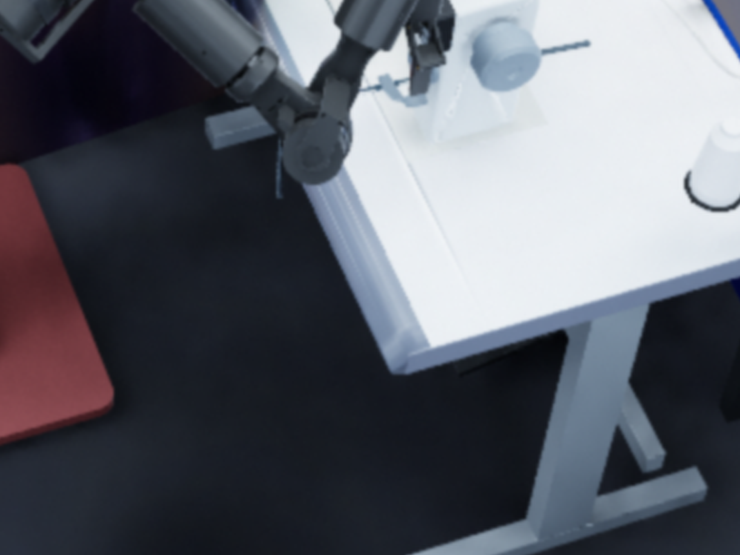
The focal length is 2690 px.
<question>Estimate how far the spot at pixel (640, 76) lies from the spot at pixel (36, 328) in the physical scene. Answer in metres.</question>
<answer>1.06</answer>
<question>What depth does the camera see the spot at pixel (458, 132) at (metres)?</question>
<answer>3.30</answer>
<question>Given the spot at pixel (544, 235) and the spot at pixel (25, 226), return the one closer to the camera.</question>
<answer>spot at pixel (544, 235)</answer>
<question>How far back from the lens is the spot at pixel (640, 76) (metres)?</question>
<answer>3.40</answer>
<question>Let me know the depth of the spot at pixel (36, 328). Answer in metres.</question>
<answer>3.96</answer>
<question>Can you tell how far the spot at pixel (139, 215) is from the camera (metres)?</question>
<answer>4.13</answer>
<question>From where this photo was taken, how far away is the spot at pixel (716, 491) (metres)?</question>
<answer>3.92</answer>
